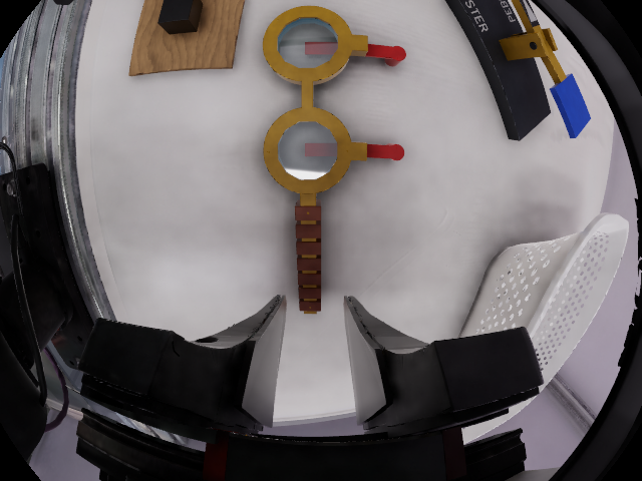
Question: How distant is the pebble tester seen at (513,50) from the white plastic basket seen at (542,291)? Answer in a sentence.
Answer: My estimate is 17.9 cm.

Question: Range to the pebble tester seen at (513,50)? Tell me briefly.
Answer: 11.3 cm.

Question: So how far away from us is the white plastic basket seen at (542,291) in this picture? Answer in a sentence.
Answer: I'd estimate 12.7 cm.

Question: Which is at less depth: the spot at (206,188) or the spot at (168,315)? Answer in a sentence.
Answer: The spot at (206,188) is nearer.

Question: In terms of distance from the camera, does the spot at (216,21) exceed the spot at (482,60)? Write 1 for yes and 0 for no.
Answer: 0

